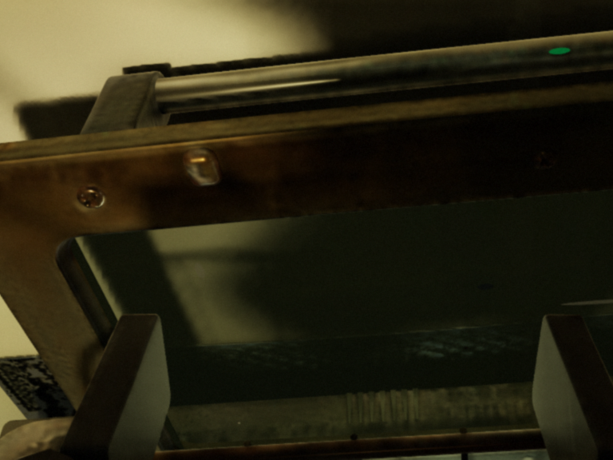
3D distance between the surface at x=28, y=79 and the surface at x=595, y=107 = 7.5 in.
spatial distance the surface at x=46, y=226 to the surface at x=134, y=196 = 1.2 in.
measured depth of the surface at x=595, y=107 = 7.9 in.
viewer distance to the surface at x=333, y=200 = 9.0 in.
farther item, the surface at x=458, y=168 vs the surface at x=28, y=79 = The surface at x=28, y=79.
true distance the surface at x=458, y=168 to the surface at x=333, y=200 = 1.5 in.
